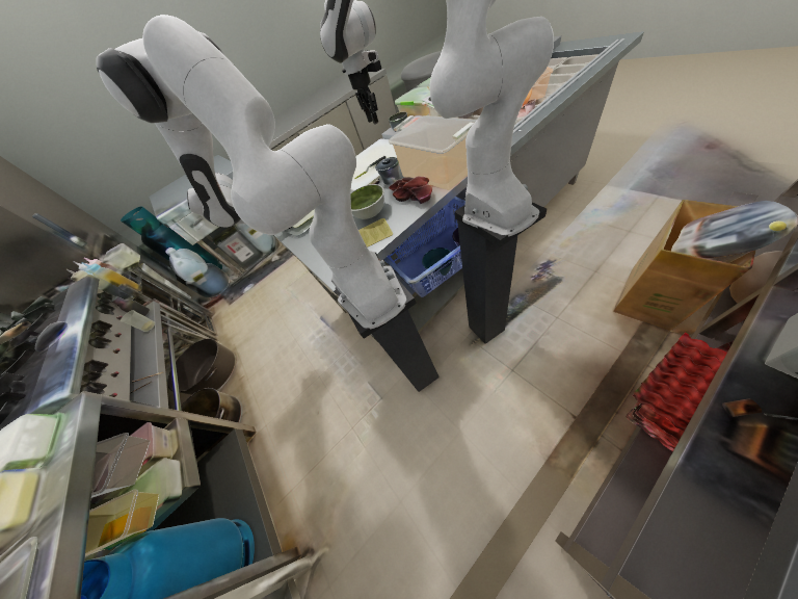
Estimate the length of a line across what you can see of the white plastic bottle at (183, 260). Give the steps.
Actual size ≈ 38.7 cm
Edge pixels: (170, 247), (200, 277)
Size in the image = √((200 − 170)² + (277 − 247)²) = 42 px
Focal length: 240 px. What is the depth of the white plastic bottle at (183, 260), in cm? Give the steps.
Distance from the camera = focal length × actual size / size in the image = 240 × 38.7 / 42 = 221.1 cm
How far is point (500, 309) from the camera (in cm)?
115.7
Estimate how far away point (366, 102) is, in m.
0.942
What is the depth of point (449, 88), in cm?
47.7
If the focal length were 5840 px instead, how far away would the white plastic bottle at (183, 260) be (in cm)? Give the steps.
Distance from the camera = focal length × actual size / size in the image = 5840 × 38.7 / 42 = 5381.1 cm
